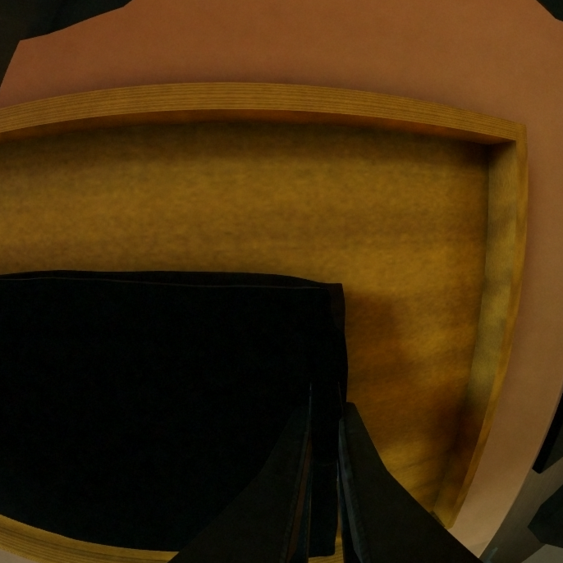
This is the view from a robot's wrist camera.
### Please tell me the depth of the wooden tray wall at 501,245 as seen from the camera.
0.113 metres

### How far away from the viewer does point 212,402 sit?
0.099 metres

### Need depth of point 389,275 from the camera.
0.117 metres

